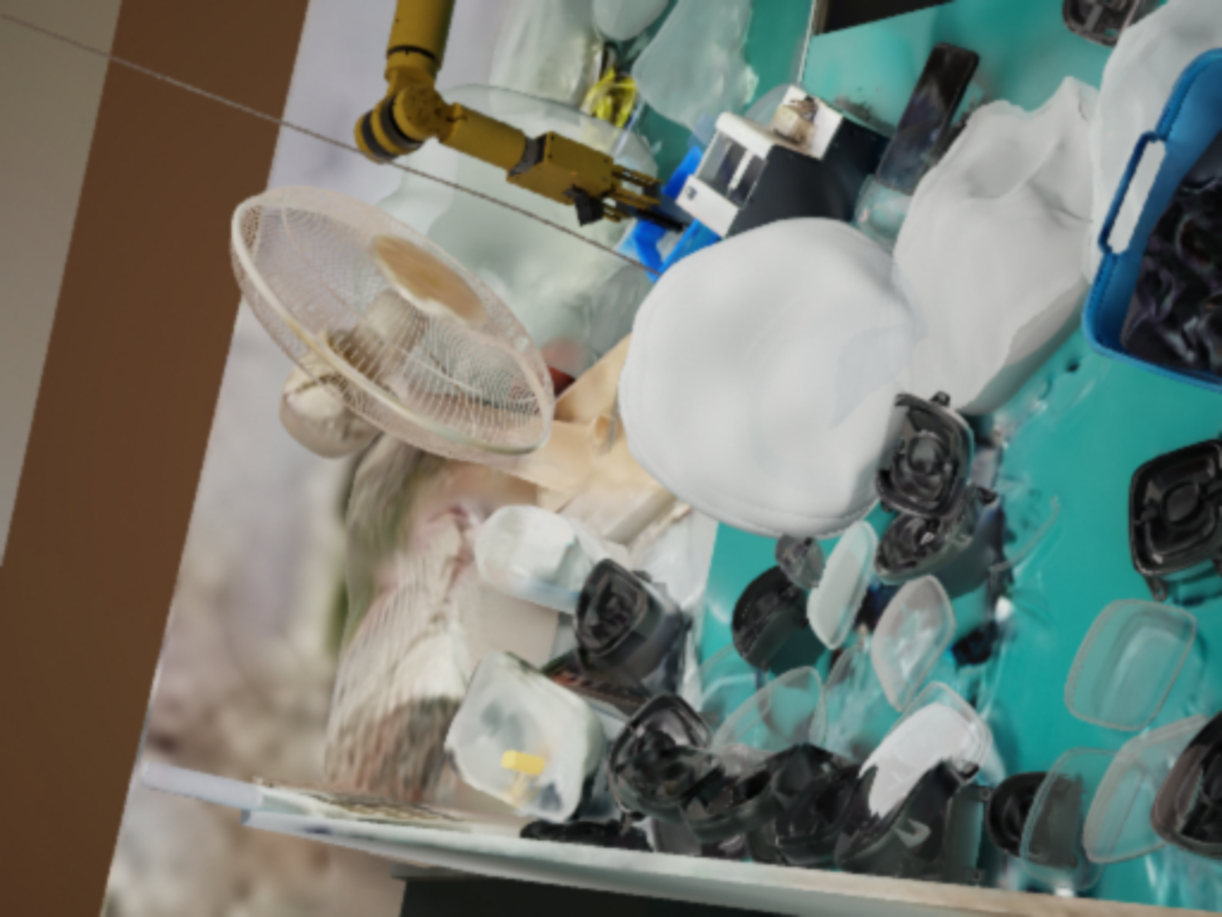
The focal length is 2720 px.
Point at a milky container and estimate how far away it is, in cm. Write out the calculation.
Pixel: (514, 729)
Endpoints: (516, 806), (573, 692)
Size in pixels = √((573 − 516)² + (806 − 692)²) = 127 px
Real size ≈ 14.2 cm
Distance = focal length × real size / size in pixels = 2720 × 14.2 / 127 = 304.1 cm
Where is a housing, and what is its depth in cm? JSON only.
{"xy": [657, 782], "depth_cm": 283.5}
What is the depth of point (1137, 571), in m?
2.506
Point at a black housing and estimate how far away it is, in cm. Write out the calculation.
Pixel: (929, 450)
Endpoints: (911, 515), (944, 391)
Size in pixels = √((944 − 911)² + (515 − 391)²) = 128 px
Real size ≈ 12.9 cm
Distance = focal length × real size / size in pixels = 2720 × 12.9 / 128 = 274.1 cm
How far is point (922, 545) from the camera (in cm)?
271.7
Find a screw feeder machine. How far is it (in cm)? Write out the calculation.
Pixel: (748, 165)
Endpoints: (711, 137), (854, 208)
Size in pixels = √((854 − 711)² + (208 − 137)²) = 160 px
Real size ≈ 18.1 cm
Distance = focal length × real size / size in pixels = 2720 × 18.1 / 160 = 307.7 cm
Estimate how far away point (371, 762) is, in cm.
327.3
